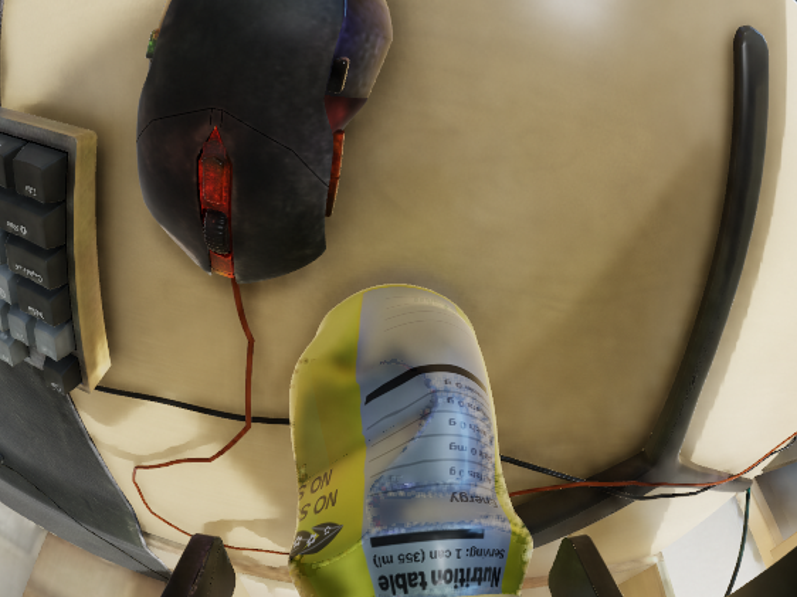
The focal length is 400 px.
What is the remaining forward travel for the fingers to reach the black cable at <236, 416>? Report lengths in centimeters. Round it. ~10 cm
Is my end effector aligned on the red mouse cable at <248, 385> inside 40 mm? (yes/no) no
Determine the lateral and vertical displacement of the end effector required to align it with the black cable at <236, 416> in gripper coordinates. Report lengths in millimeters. left 84 mm, down 25 mm
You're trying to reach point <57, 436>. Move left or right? left
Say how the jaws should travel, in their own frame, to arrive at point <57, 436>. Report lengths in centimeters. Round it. left 28 cm, down 9 cm, forward 13 cm
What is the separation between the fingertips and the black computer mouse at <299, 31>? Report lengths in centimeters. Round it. ~13 cm
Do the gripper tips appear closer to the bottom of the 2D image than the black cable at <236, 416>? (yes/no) yes
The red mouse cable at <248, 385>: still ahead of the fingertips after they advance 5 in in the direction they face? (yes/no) no
